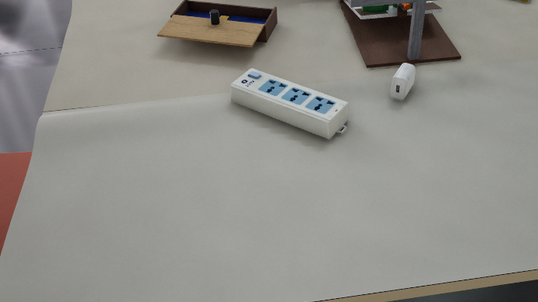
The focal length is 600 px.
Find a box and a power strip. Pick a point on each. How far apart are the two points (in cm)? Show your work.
Box: pixel (187, 21), depth ≈ 105.2 cm
Power strip: pixel (293, 98), depth ≈ 87.1 cm
Offset across the image ≈ 23.6 cm
Depth offset = 105.2 - 87.1 = 18.1 cm
Total distance = sqrt(offset across the image^2 + depth offset^2) = sqrt(23.6^2 + 18.1^2) = 29.7 cm
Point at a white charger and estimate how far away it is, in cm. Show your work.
Pixel: (402, 80)
Edges: (392, 97), (413, 65)
Span in the image = sqrt((413 - 392)^2 + (97 - 65)^2) = 38 px
Real span ≈ 5.9 cm
Distance from the camera = focal length * real span / span in the image = 600 * 5.9 / 38 = 93.2 cm
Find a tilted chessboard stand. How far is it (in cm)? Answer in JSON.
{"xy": [395, 34], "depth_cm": 105.8}
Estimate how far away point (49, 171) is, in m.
0.806
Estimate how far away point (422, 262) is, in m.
0.677
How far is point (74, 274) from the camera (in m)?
0.671
